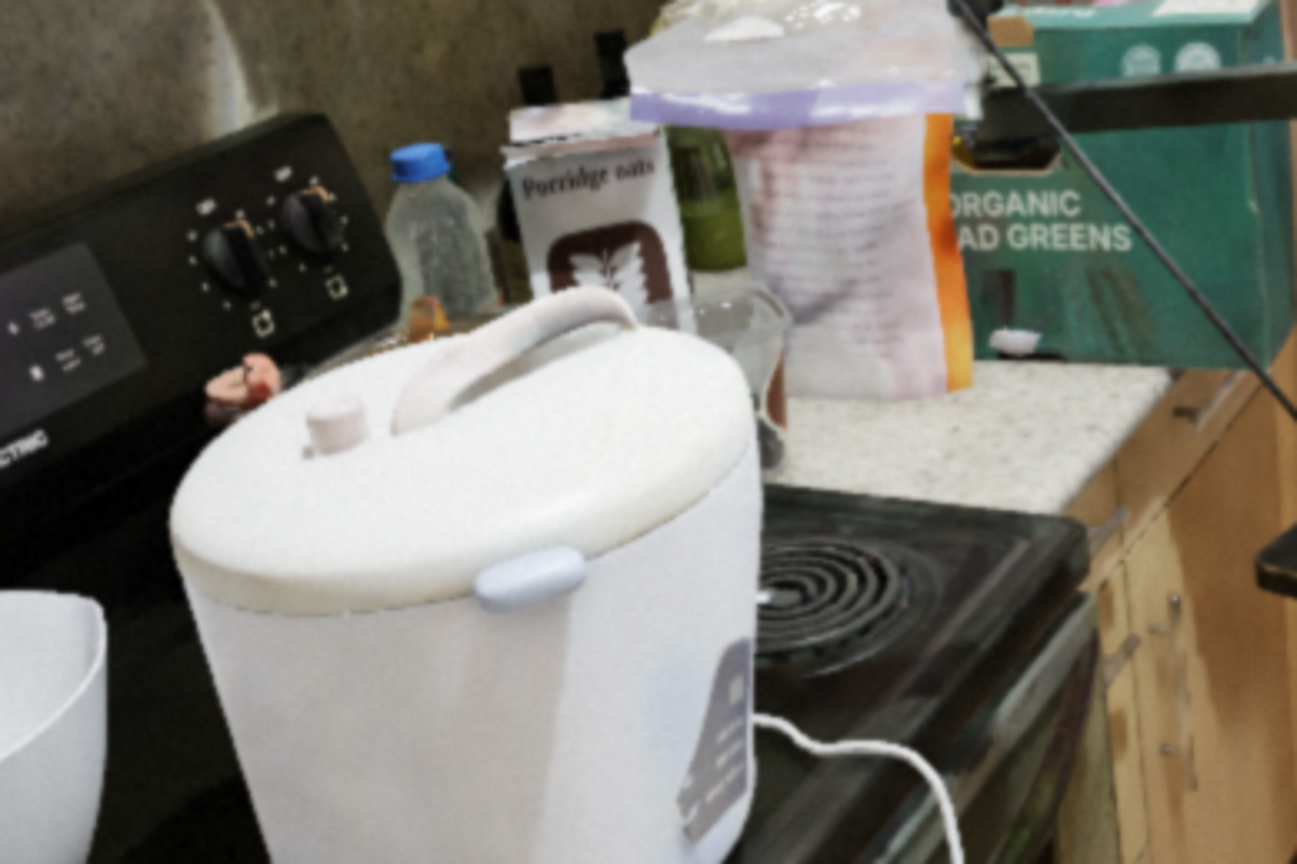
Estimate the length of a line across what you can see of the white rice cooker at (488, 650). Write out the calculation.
True size ≈ 25.5 cm
Opposite edges: (230, 732), (760, 565)
Size in pixels = √((760 - 230)² + (732 - 565)²) = 556 px
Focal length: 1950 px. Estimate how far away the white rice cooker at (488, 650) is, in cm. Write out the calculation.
Distance = focal length × true size / size in pixels = 1950 × 25.5 / 556 = 89.4 cm
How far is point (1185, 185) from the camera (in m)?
1.549
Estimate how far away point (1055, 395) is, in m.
1.608
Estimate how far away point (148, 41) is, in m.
1.447
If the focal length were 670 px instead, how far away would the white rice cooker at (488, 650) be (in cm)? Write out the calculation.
Distance = focal length × true size / size in pixels = 670 × 25.5 / 556 = 30.7 cm
